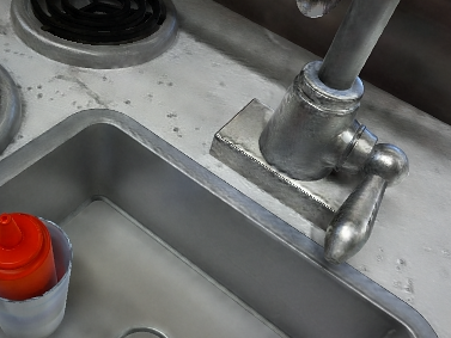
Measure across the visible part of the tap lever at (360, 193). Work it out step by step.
True span ≈ 7.0 cm
Endpoints: (324, 253), (390, 144)
Span in the image = √((390 − 324)² + (253 − 144)²) = 127 px
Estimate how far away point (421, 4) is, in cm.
32.7
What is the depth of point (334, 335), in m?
0.27
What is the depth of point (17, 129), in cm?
29.2
